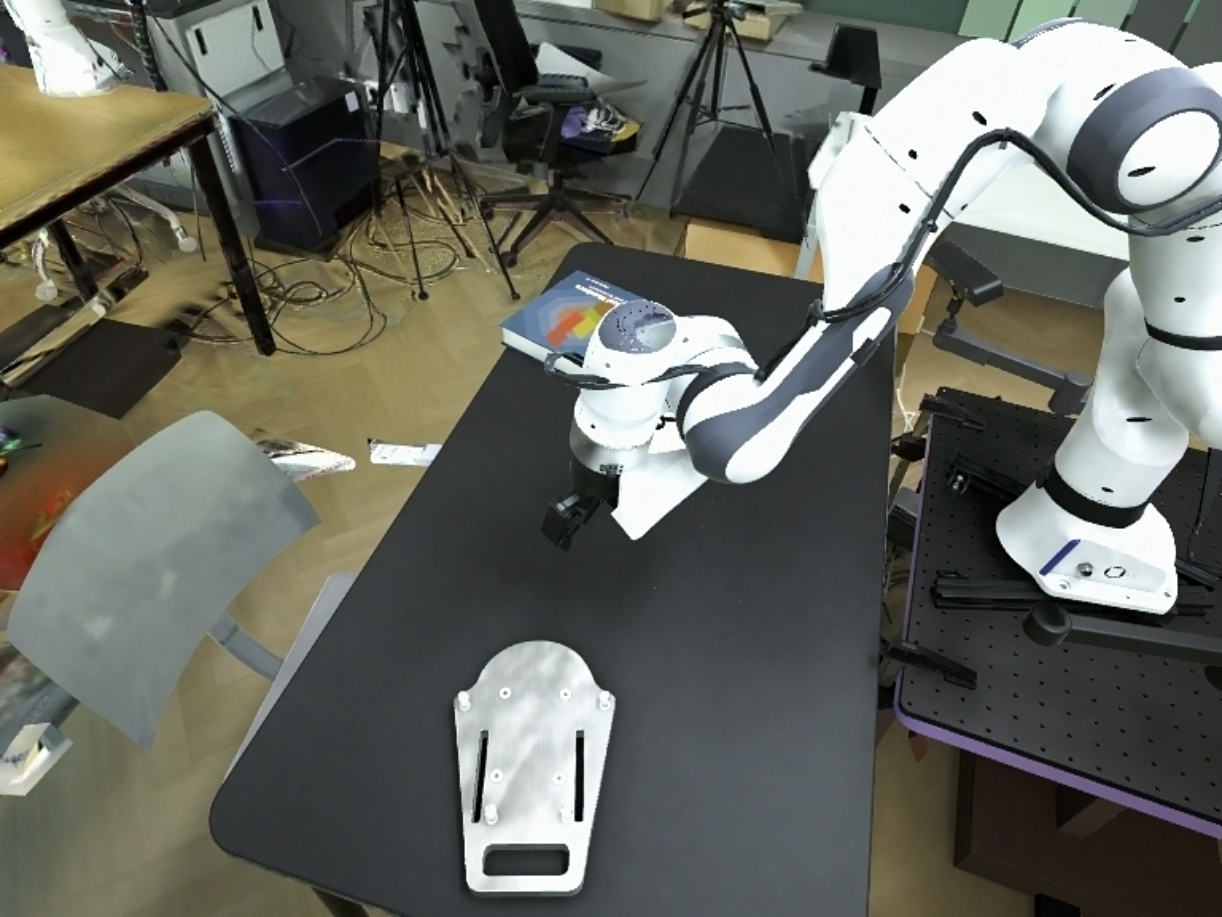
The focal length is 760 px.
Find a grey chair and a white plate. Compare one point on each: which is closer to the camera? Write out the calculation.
Grey chair: at (143, 521), depth ≈ 108.5 cm
White plate: at (529, 714), depth ≈ 87.6 cm
Comparison: 87.6 < 108.5
Closer: white plate
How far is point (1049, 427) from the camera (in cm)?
126.6
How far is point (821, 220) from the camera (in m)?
0.653
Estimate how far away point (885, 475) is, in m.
1.201
